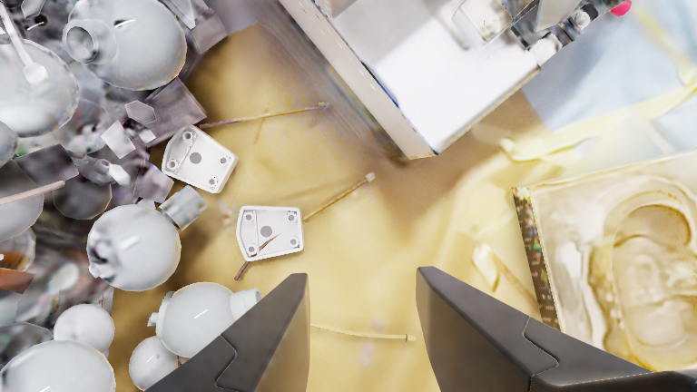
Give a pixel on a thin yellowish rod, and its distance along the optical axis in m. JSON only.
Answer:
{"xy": [407, 338], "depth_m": 0.222}

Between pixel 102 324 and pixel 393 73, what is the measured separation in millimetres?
145

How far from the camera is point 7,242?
0.165m

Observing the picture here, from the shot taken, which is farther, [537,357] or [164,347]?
[164,347]

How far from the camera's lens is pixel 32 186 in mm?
150

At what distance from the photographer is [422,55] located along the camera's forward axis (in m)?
0.150

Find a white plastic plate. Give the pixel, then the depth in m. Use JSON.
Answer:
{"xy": [188, 145], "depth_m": 0.219}

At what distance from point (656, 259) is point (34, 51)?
26.1 cm

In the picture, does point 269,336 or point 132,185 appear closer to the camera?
point 269,336

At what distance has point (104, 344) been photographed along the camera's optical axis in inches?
6.74

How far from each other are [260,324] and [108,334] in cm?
12.9

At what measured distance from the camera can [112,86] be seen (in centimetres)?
19.4

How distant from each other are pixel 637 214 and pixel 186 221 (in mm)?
207

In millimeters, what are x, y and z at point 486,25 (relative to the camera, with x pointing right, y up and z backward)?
(43, 53, -137)

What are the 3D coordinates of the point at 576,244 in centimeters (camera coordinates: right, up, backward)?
(10.6, -2.3, -20.4)

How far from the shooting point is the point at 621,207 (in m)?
0.198

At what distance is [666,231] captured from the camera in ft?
0.678

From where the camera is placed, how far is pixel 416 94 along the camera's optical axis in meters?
0.151

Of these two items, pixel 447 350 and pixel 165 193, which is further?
pixel 165 193
